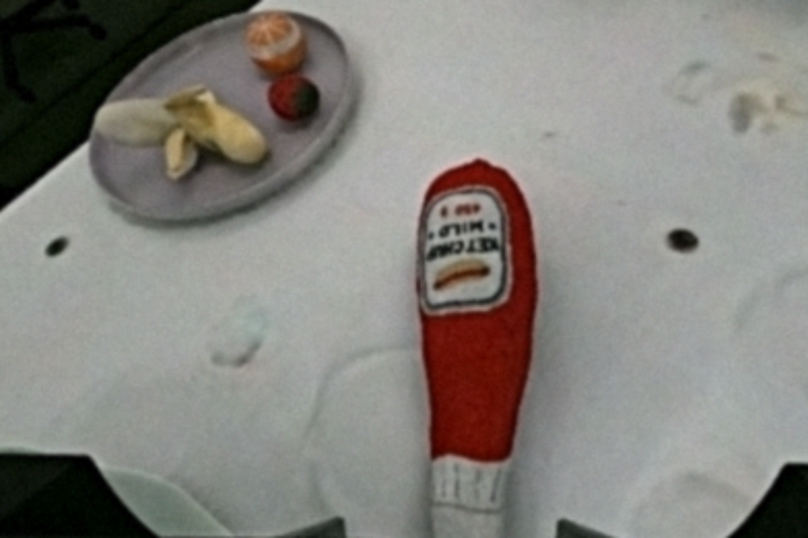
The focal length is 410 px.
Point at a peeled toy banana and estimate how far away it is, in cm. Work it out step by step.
Location: (236, 139)
Opposite edges: (118, 146), (247, 120)
Apparent size = √((247 − 118)² + (146 − 120)²) = 132 px
True size ≈ 10.7 cm
Distance = focal length × true size / apparent size = 410 × 10.7 / 132 = 33.2 cm
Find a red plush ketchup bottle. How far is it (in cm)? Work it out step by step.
Location: (481, 378)
Opposite edges: (424, 365), (529, 365)
Apparent size = 529 − 424 = 105 px
True size ≈ 5.9 cm
Distance = focal length × true size / apparent size = 410 × 5.9 / 105 = 23.0 cm
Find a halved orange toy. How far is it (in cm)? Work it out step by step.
Location: (275, 52)
Opposite edges: (254, 63), (295, 22)
Apparent size = √((295 − 254)² + (63 − 22)²) = 58 px
True size ≈ 5.7 cm
Distance = focal length × true size / apparent size = 410 × 5.7 / 58 = 40.3 cm
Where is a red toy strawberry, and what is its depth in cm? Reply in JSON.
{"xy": [285, 93], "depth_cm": 36.7}
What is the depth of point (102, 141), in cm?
42.0
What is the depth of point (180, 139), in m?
0.342
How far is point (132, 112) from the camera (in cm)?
34.0
